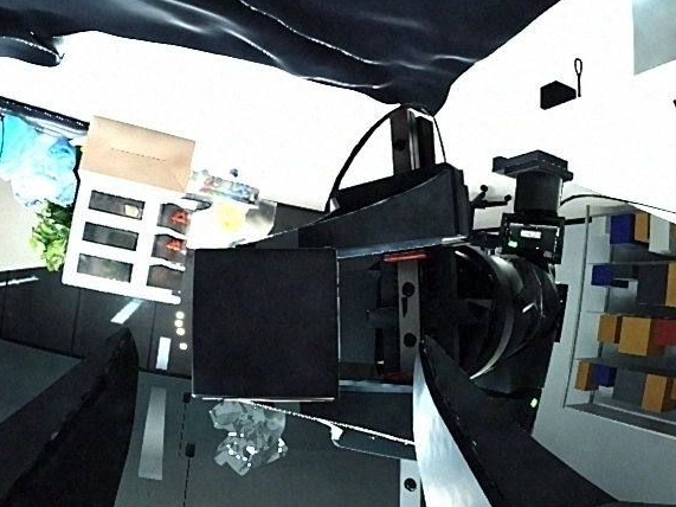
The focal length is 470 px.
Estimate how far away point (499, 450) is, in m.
0.066
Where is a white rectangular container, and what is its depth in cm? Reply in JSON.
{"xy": [136, 252], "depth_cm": 73.3}
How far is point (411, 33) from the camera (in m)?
0.314
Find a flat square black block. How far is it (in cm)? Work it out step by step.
Location: (276, 346)
Endpoints: (265, 247), (265, 400)
Span in pixels = 400 - 247 = 153 px
True span ~ 3.9 cm
Distance = focal length * true span / span in pixels = 470 * 3.9 / 153 = 12.0 cm
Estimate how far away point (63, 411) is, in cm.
7.1
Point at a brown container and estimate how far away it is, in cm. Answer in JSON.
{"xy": [114, 142], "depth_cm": 67.0}
